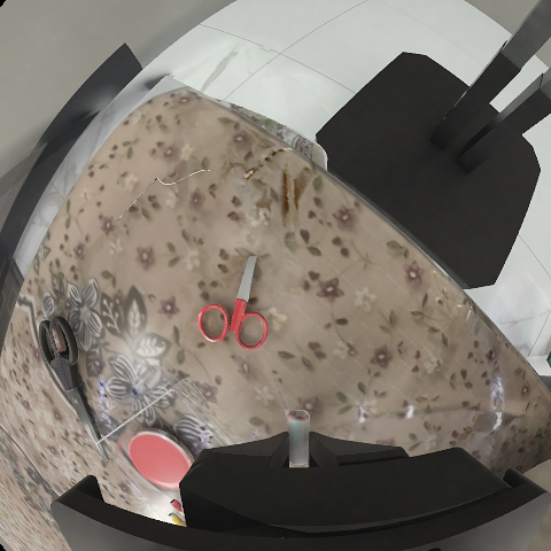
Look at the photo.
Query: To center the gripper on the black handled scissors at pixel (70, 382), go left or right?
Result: Left, I think.
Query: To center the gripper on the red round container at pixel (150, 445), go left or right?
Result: Left, I think.
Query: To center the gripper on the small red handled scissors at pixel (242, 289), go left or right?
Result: Left, I think.
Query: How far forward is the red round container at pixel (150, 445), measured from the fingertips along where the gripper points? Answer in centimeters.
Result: 1.0 centimeters.
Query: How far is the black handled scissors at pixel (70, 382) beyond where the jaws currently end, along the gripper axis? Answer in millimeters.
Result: Estimated 9 millimeters.
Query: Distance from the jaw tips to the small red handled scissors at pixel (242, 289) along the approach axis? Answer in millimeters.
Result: Looks like 9 millimeters.
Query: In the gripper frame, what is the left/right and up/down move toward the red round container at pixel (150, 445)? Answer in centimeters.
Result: Go 9.0 centimeters left and 1.9 centimeters down.
